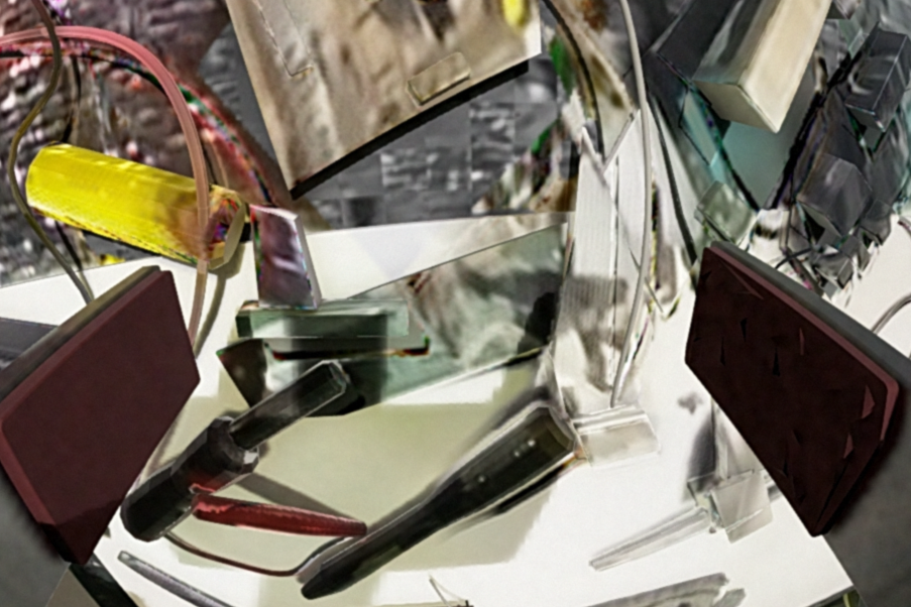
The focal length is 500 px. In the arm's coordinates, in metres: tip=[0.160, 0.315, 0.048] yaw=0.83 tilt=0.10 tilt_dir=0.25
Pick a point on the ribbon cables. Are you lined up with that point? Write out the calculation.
Ribbon cables: at (602, 261)
Where the gripper would land: (412, 196)
Offset right in the picture ≈ 0.057 m
Offset up in the picture ≈ -0.021 m
Picture right, in the arm's axes = (cos(yaw), sin(yaw)) = (cos(0.83), sin(0.83)) = (0.675, 0.738)
Picture up, in the arm's axes = (-sin(yaw), cos(yaw)) = (-0.738, 0.675)
Move = offset right × picture right + offset up × picture up = 0.057 × (0.675, 0.738) + (-0.021) × (-0.738, 0.675) = (0.054, 0.028) m
Goal = tip + move = (0.160, 0.315) + (0.054, 0.028) = (0.214, 0.343) m
Distance to move = √(0.054² + 0.028²) = 0.061 m
Lined up (within 0.02 m)? 0.061 ≥ 0.02, so no
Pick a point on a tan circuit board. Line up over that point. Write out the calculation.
Tan circuit board: at (364, 32)
Where the gripper would land: (412, 196)
Offset right in the picture ≈ -0.009 m
Offset up in the picture ≈ 0.047 m
Picture right, in the arm's axes = (cos(yaw), sin(yaw)) = (cos(0.83), sin(0.83)) = (0.675, 0.738)
Picture up, in the arm's axes = (-sin(yaw), cos(yaw)) = (-0.738, 0.675)
Move = offset right × picture right + offset up × picture up = -0.009 × (0.675, 0.738) + 0.047 × (-0.738, 0.675) = (-0.041, 0.025) m
Goal = tip + move = (0.160, 0.315) + (-0.041, 0.025) = (0.119, 0.340) m
Distance to move = √((-0.041)² + 0.025²) = 0.048 m
Lined up before moving (within 0.02 m)? 0.048 ≥ 0.02, so no
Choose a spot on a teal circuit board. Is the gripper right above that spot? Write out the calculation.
Teal circuit board: at (711, 108)
Where the gripper would land: (412, 196)
Offset right in the picture ≈ 0.090 m
Offset up in the picture ≈ 0.029 m
Picture right, in the arm's axes = (cos(yaw), sin(yaw)) = (cos(0.83), sin(0.83)) = (0.675, 0.738)
Picture up, in the arm's axes = (-sin(yaw), cos(yaw)) = (-0.738, 0.675)
Move = offset right × picture right + offset up × picture up = 0.090 × (0.675, 0.738) + 0.029 × (-0.738, 0.675) = (0.039, 0.086) m
Goal = tip + move = (0.160, 0.315) + (0.039, 0.086) = (0.199, 0.401) m
Distance to move = √(0.039² + 0.086²) = 0.094 m
Lined up (within 0.02 m)? 0.094 ≥ 0.02, so no
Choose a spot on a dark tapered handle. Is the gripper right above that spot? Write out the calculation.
Dark tapered handle: at (545, 439)
Where the gripper would land: (412, 196)
Offset right in the picture ≈ 0.038 m
Offset up in the picture ≈ -0.079 m
Picture right, in the arm's axes = (cos(yaw), sin(yaw)) = (cos(0.83), sin(0.83)) = (0.675, 0.738)
Picture up, in the arm's axes = (-sin(yaw), cos(yaw)) = (-0.738, 0.675)
Move = offset right × picture right + offset up × picture up = 0.038 × (0.675, 0.738) + (-0.079) × (-0.738, 0.675) = (0.084, -0.025) m
Goal = tip + move = (0.160, 0.315) + (0.084, -0.025) = (0.244, 0.290) m
Distance to move = √(0.084² + (-0.025)²) = 0.088 m
Lined up (within 0.02 m)? 0.088 ≥ 0.02, so no
